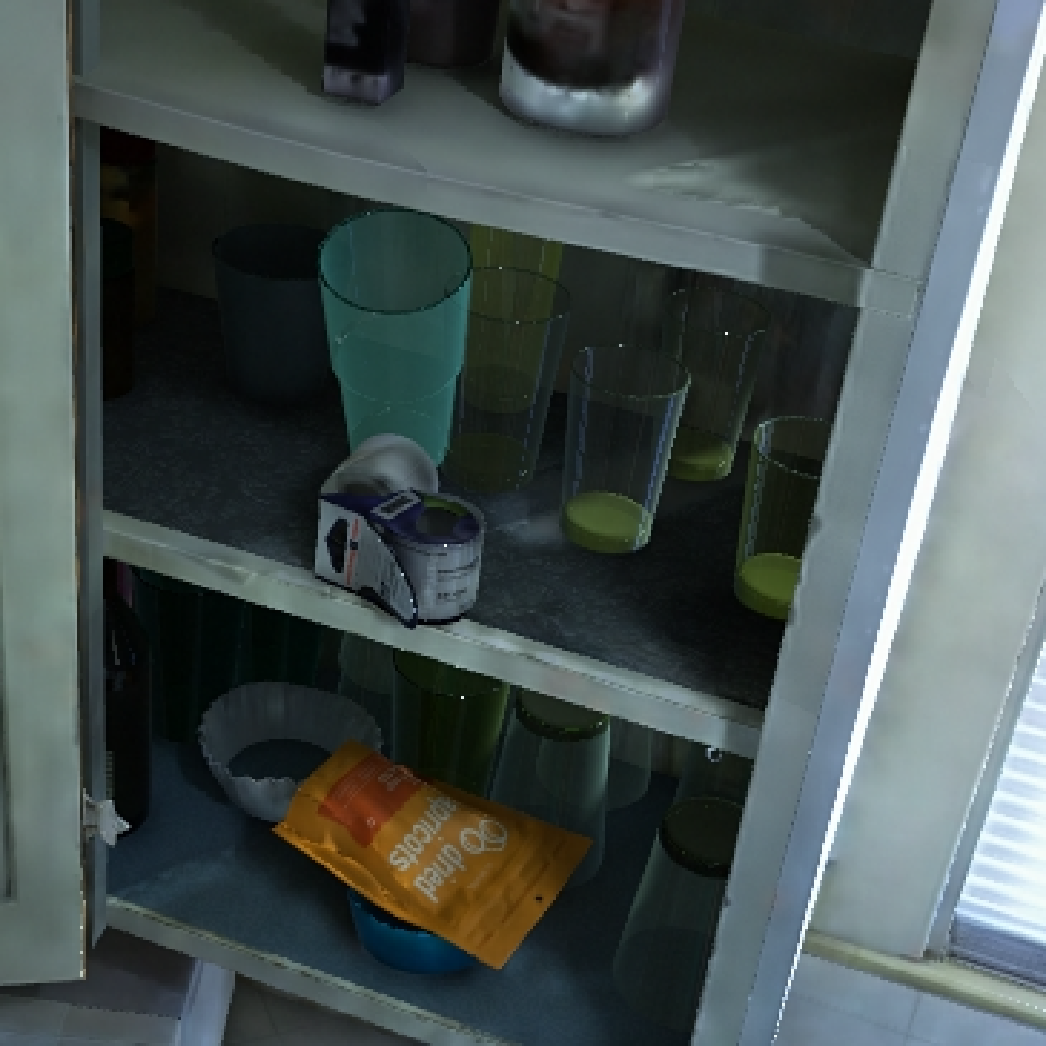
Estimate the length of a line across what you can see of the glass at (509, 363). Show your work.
Real span ≈ 14.2 cm
Endpoints: (490, 492), (524, 269)
Apparent span = sqrt((524 - 490)^2 + (492 - 269)^2) = 226 px
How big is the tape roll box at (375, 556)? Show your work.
Real span ≈ 9.8 cm
Endpoints: (315, 553), (480, 562)
Apparent span = sqrt((480 - 315)^2 + (562 - 553)^2) = 165 px
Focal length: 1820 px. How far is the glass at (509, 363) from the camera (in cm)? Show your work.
Depth = focal length * real span / apparent span = 1820 * 14.2 / 226 = 114.4 cm
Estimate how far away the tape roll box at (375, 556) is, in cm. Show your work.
Depth = focal length * real span / apparent span = 1820 * 9.8 / 165 = 108.1 cm
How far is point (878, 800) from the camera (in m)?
1.329
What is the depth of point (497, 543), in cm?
110.0
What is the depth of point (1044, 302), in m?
1.106
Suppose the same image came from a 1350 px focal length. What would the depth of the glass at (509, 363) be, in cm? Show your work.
Depth = focal length * real span / apparent span = 1350 * 14.2 / 226 = 84.8 cm
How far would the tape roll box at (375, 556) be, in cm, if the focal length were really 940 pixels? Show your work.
Depth = focal length * real span / apparent span = 940 * 9.8 / 165 = 55.8 cm
